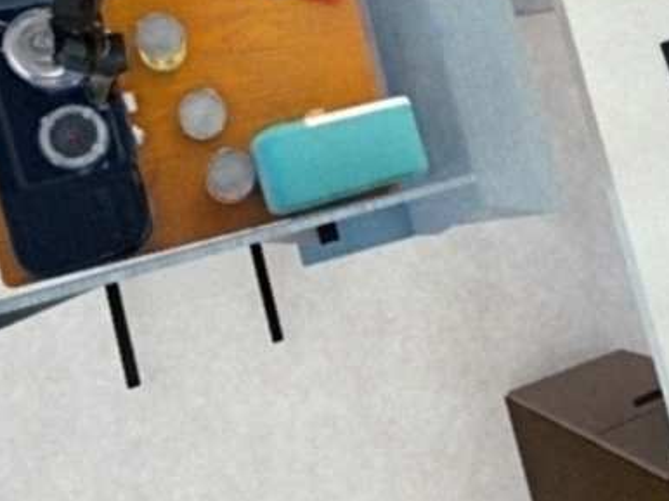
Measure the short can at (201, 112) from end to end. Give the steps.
Physical size: about 7.0 cm
Endpoints: (195, 92), (210, 138)
Size in pixels = sqrt((210 - 195)^2 + (138 - 92)^2) = 48 px
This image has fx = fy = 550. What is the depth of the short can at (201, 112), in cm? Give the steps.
Depth = focal length * physical size / size in pixels = 550 * 7.0 / 48 = 80.2 cm
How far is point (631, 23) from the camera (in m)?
1.001
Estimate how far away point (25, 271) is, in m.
0.702
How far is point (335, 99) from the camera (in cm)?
87.4
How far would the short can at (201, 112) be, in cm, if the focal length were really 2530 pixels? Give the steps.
Depth = focal length * physical size / size in pixels = 2530 * 7.0 / 48 = 369.0 cm
